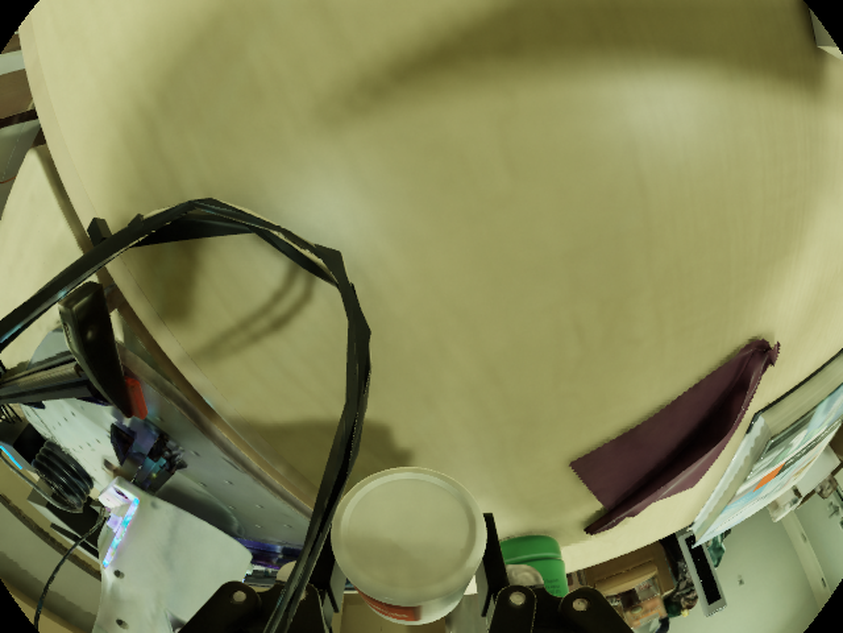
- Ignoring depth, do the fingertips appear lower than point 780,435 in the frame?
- Yes.
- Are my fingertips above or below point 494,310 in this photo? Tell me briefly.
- The fingertips appear below point 494,310 in the photo.
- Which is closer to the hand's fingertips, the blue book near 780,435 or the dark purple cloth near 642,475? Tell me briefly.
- Closer one's the dark purple cloth.
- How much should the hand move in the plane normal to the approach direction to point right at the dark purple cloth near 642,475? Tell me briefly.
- Go 6.0 inches right and 1.3 inches down.
